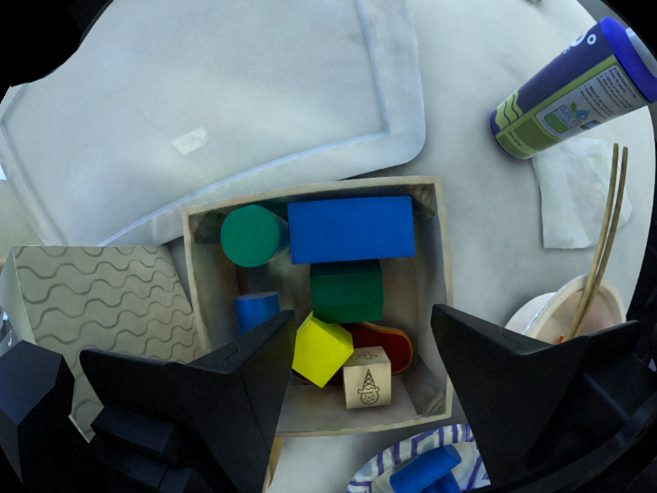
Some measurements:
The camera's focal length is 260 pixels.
fingertip advance needed to reach the blue cylinder at pixel (x=426, y=468) (centimetres) = 1
in-plane offset from the gripper's centerline to the blue cylinder at pixel (x=426, y=468) (centimetres; count right and down as positive) = [+6, +15]
required lateral move for the chopstick at pixel (x=592, y=274) = right
